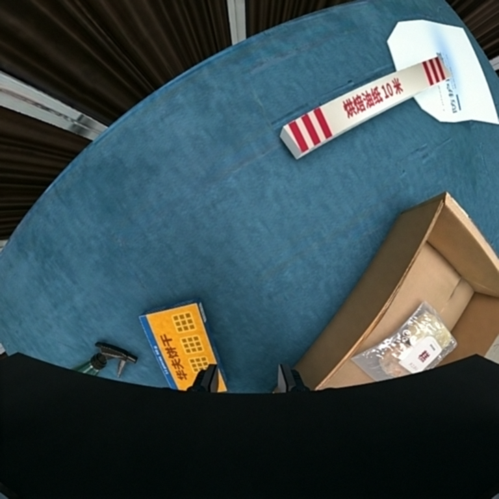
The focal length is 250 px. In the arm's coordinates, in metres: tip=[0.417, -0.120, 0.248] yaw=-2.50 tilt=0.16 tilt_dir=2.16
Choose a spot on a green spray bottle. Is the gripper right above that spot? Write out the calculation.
Green spray bottle: at (94, 361)
Going straight down, the gripper lands at: (250, 296)
Offset right in the image ≈ -0.273 m
Offset up in the image ≈ -0.128 m
Image right, in the arm's axes = (cos(yaw), sin(yaw)) = (cos(-2.50), sin(-2.50)) = (-0.801, -0.598)
Image up, in the arm's axes = (-sin(yaw), cos(yaw)) = (0.598, -0.801)
Move = offset right * image right + offset up * image up = -0.273 * (-0.801, -0.598) + (-0.128) * (0.598, -0.801) = (0.142, 0.266) m
New position = tip + move = (0.417, -0.120) + (0.142, 0.266) = (0.559, 0.146) m
Distance to move = sqrt(0.142^2 + 0.266^2) = 0.302 m
Lined up (within 0.02 m)? 0.302 >= 0.02, so no
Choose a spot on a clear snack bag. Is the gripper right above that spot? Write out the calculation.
Clear snack bag: at (413, 350)
Going straight down, the gripper lands at: (250, 296)
Offset right in the image ≈ 0.270 m
Offset up in the image ≈ -0.092 m
Image right, in the arm's axes = (cos(yaw), sin(yaw)) = (cos(-2.50), sin(-2.50)) = (-0.801, -0.598)
Image up, in the arm's axes = (-sin(yaw), cos(yaw)) = (0.598, -0.801)
Move = offset right * image right + offset up * image up = 0.270 * (-0.801, -0.598) + (-0.092) * (0.598, -0.801) = (-0.271, -0.088) m
New position = tip + move = (0.417, -0.120) + (-0.271, -0.088) = (0.146, -0.208) m
Distance to move = sqrt((-0.271)^2 + (-0.088)^2) = 0.285 m
Lined up (within 0.02 m)? 0.285 >= 0.02, so no
